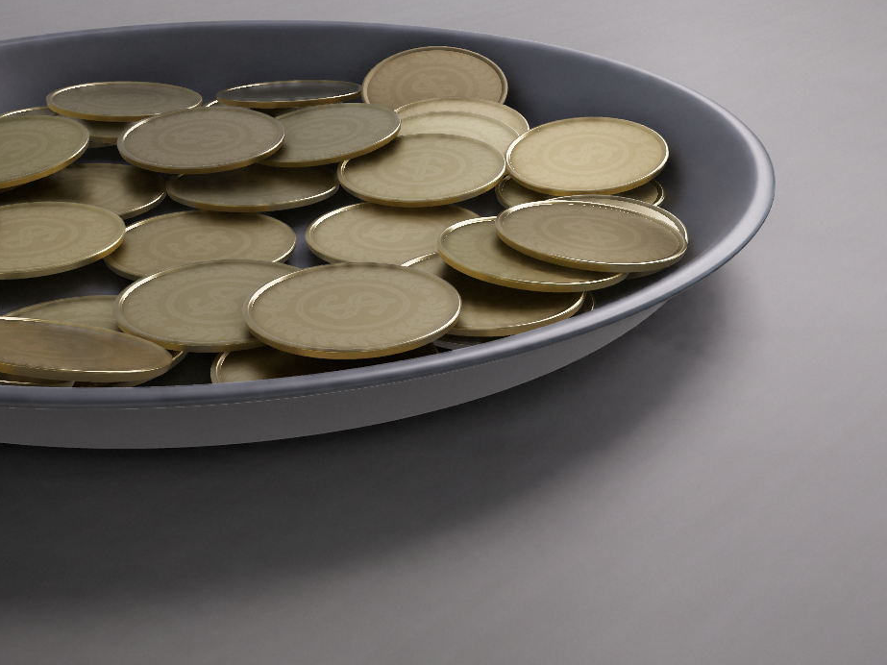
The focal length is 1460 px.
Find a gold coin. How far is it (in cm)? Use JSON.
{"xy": [323, 315], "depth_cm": 22.3}
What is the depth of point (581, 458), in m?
0.201
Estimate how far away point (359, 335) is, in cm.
21.6
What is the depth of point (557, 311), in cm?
23.1
